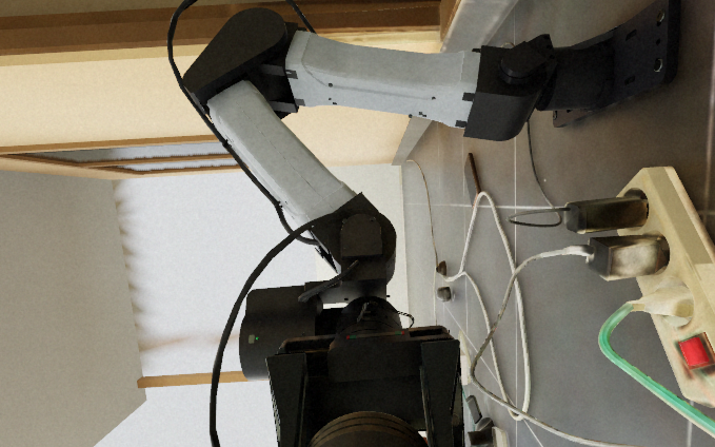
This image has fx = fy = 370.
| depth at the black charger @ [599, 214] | 30.9 centimeters |
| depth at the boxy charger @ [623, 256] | 28.5 centimeters |
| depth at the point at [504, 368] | 76.3 centimeters |
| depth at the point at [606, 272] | 29.4 centimeters |
